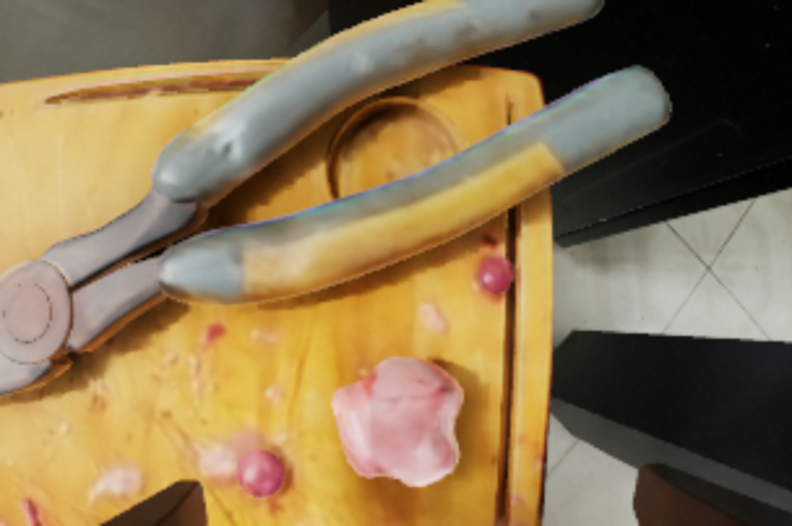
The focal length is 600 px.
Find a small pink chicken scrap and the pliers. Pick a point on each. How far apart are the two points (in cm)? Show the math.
Small pink chicken scrap: pixel (412, 402), depth ≈ 13.0 cm
Pliers: pixel (102, 274), depth ≈ 13.4 cm
Difference in the image plane ≈ 8.0 cm
Depth difference = 13.4 − 13.0 = 0.4 cm
Distance = √(difference in the image plane² + depth difference²) = √(8.0² + 0.4²) = 8.0 cm
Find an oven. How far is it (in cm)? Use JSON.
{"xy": [725, 193], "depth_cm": 45.3}
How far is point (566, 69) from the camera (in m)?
0.47
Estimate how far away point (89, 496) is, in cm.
14.3
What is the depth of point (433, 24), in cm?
12.8
